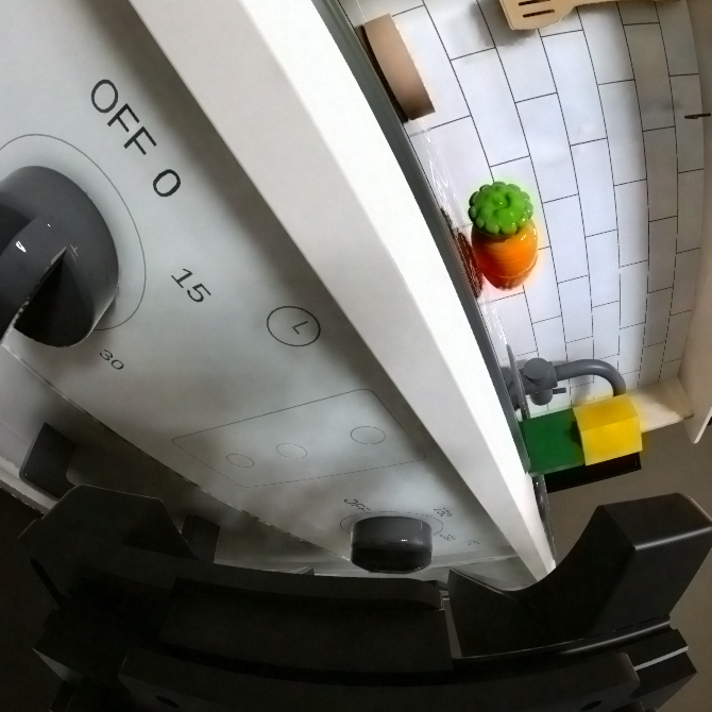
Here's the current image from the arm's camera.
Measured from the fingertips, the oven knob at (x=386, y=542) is 16 mm away.
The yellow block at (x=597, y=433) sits 159 mm from the gripper's fingertips.
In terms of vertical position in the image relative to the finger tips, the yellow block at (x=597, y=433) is further up.
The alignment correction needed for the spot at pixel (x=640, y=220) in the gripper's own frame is 254 mm to the right and 167 mm up.
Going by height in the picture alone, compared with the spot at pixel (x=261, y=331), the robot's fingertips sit lower.
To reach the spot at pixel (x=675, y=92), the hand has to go right.
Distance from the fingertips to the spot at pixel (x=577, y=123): 345 mm.
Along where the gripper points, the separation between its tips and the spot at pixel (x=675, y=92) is 160 mm.
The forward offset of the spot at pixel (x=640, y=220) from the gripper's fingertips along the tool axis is 228 mm.
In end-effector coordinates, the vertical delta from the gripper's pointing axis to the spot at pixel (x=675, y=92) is 286 mm up.
